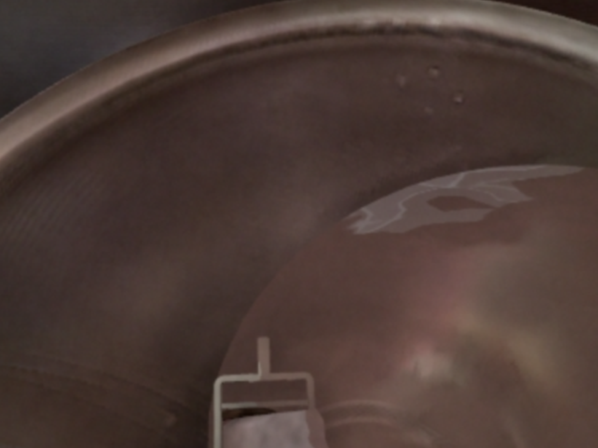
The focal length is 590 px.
Along the camera's viewing axis, pixel column 137, row 305 is 7.2 in out.
Pixel column 420, row 144 sits 6.9 in from the camera.
Pixel column 303, row 13 appears at a camera distance of 6.0 in.
